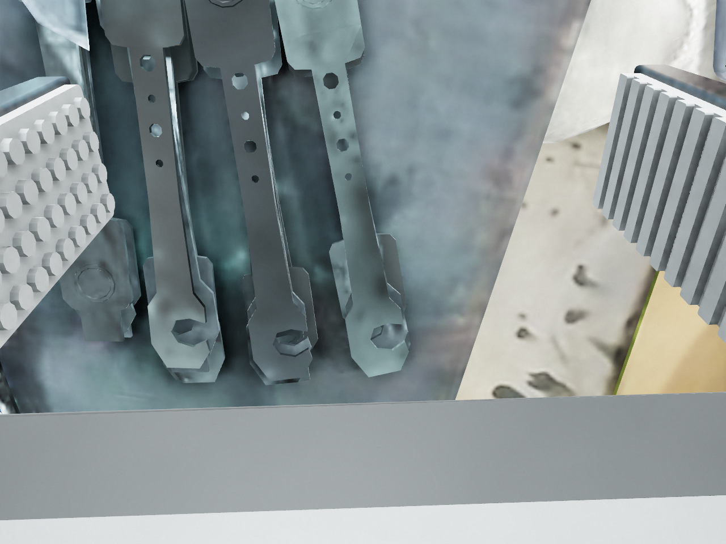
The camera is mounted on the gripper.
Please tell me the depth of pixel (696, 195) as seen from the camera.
6.6 centimeters
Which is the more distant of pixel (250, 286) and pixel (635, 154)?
Pixel (250, 286)
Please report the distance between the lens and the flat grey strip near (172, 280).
22.0 centimeters
